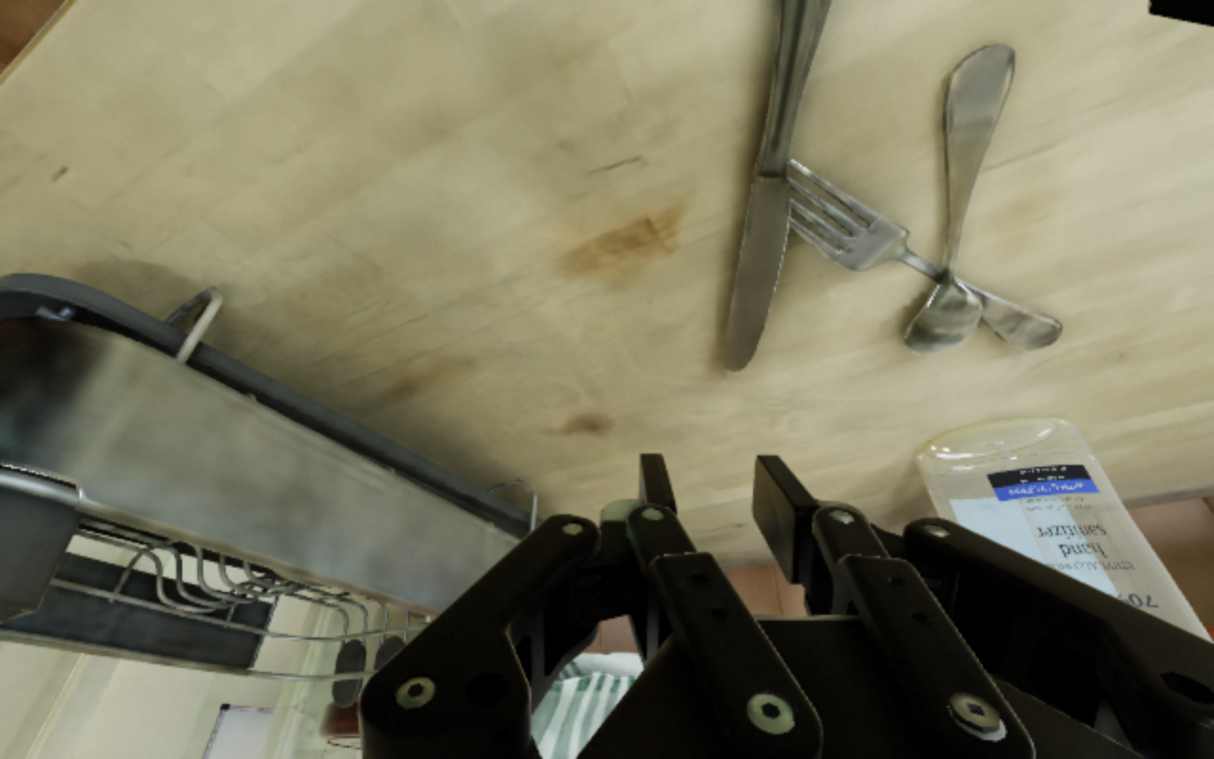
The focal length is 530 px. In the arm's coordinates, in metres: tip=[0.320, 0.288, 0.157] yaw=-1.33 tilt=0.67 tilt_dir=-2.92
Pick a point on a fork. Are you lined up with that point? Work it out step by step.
Fork: pixel (875, 251)
Going straight down, the gripper lands at: (676, 237)
Gap right in the picture ≈ 0.085 m
Gap up in the picture ≈ 0.006 m (as if seen from straight overhead; perspective puts the point's pixel below the landing spot)
Picture right, in the arm's axes = (cos(yaw), sin(yaw)) = (cos(-1.33), sin(-1.33)) = (0.238, -0.971)
Picture up, in the arm's axes = (-sin(yaw), cos(yaw)) = (0.971, 0.238)
Move = gap right × picture right + gap up × picture up = 0.085 × (0.238, -0.971) + 0.006 × (0.971, 0.238) = (0.026, -0.081) m
Target = tip + move = (0.320, 0.288) + (0.026, -0.081) = (0.346, 0.207) m
Distance to move = √(0.026² + (-0.081)²) = 0.085 m
Lined up (within 0.02 m)? 0.085 ≥ 0.02, so no
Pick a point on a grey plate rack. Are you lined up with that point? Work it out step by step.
Grey plate rack: pixel (103, 407)
Going straight down, the gripper lands at: (676, 237)
Gap right in the picture ≈ -0.219 m
Gap up in the picture ≈ -0.013 m
Picture right, in the arm's axes = (cos(yaw), sin(yaw)) = (cos(-1.33), sin(-1.33)) = (0.238, -0.971)
Picture up, in the arm's axes = (-sin(yaw), cos(yaw)) = (0.971, 0.238)
Move = gap right × picture right + gap up × picture up = -0.219 × (0.238, -0.971) + (-0.013) × (0.971, 0.238) = (-0.065, 0.210) m
Target = tip + move = (0.320, 0.288) + (-0.065, 0.210) = (0.255, 0.498) m
Distance to move = √((-0.065)² + 0.210²) = 0.220 m
Lined up (within 0.02 m)? 0.220 ≥ 0.02, so no
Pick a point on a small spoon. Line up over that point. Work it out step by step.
Small spoon: pixel (987, 84)
Going straight down, the gripper lands at: (676, 237)
Gap right in the picture ≈ 0.101 m
Gap up in the picture ≈ 0.070 m
Picture right, in the arm's axes = (cos(yaw), sin(yaw)) = (cos(-1.33), sin(-1.33)) = (0.238, -0.971)
Picture up, in the arm's axes = (-sin(yaw), cos(yaw)) = (0.971, 0.238)
Move = gap right × picture right + gap up × picture up = 0.101 × (0.238, -0.971) + 0.070 × (0.971, 0.238) = (0.092, -0.081) m
Target = tip + move = (0.320, 0.288) + (0.092, -0.081) = (0.412, 0.207) m
Distance to move = √(0.092² + (-0.081)²) = 0.123 m
Lined up before moving (within 0.02 m)? 0.123 ≥ 0.02, so no
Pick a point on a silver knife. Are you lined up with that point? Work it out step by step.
Silver knife: pixel (801, 18)
Going straight down, the gripper lands at: (676, 237)
Gap right in the picture ≈ 0.027 m
Gap up in the picture ≈ 0.091 m
Picture right, in the arm's axes = (cos(yaw), sin(yaw)) = (cos(-1.33), sin(-1.33)) = (0.238, -0.971)
Picture up, in the arm's axes = (-sin(yaw), cos(yaw)) = (0.971, 0.238)
Move = gap right × picture right + gap up × picture up = 0.027 × (0.238, -0.971) + 0.091 × (0.971, 0.238) = (0.095, -0.005) m
Target = tip + move = (0.320, 0.288) + (0.095, -0.005) = (0.415, 0.283) m
Distance to move = √(0.095² + (-0.005)²) = 0.095 m
Lined up (within 0.02 m)? 0.095 ≥ 0.02, so no
